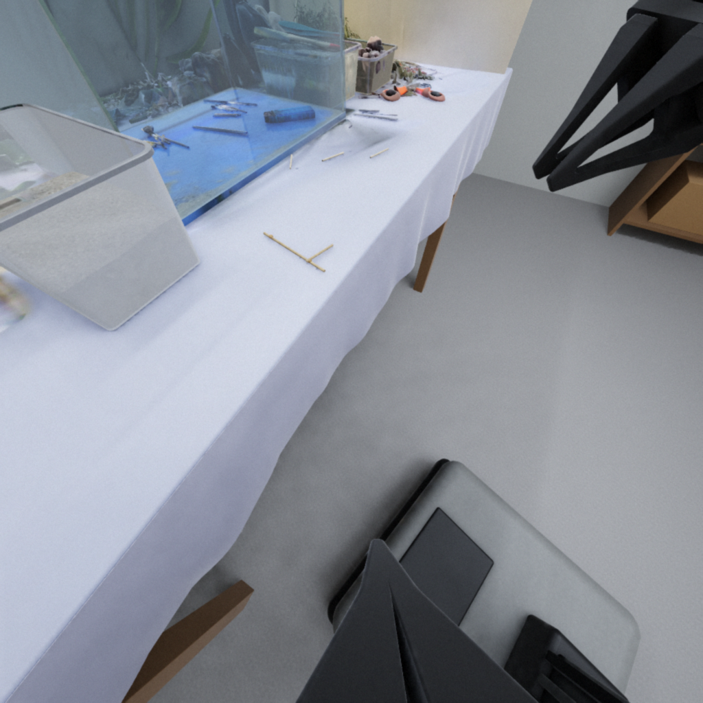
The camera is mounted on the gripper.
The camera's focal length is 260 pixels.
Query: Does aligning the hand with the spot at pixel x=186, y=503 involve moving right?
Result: No.
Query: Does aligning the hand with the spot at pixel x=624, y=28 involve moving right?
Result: Yes.
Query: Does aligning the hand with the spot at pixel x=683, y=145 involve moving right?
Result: Yes.
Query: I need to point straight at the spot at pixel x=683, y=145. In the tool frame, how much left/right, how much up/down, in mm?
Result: Right 204 millimeters, up 205 millimeters.
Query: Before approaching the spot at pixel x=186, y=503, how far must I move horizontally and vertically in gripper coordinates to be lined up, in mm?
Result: Left 125 millimeters, down 33 millimeters.
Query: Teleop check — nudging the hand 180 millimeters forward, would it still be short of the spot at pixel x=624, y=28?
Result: No.
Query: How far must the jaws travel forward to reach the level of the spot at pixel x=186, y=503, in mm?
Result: 79 millimeters.
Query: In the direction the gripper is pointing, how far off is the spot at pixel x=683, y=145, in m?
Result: 0.081 meters.
